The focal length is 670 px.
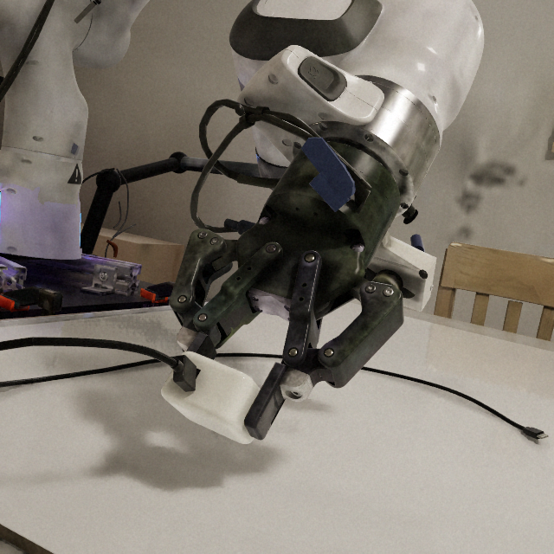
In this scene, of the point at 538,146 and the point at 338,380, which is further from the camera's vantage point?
the point at 538,146

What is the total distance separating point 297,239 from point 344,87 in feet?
0.314

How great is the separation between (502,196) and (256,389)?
71.89 inches

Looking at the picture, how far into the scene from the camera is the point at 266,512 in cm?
34.3

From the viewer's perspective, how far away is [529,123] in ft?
6.457

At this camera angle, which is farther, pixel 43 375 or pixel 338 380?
pixel 43 375

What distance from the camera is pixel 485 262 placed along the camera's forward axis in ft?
4.357

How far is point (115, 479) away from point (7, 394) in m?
0.140

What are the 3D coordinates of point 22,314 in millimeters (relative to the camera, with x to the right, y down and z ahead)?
(-306, 45, 807)

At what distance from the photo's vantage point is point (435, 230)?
2.113m

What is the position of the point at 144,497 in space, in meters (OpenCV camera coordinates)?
(-0.067, 0.111, 0.338)

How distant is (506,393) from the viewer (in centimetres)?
69.5

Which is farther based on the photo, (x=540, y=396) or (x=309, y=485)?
(x=540, y=396)

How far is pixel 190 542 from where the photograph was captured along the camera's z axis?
0.993ft

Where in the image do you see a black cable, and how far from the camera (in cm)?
[120,345], 29.7 cm

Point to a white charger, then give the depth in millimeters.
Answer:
(227, 398), 331 millimeters

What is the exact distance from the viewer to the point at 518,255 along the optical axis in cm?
131.4

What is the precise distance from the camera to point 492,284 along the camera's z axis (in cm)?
131.4

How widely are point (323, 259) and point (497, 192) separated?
176.4 centimetres
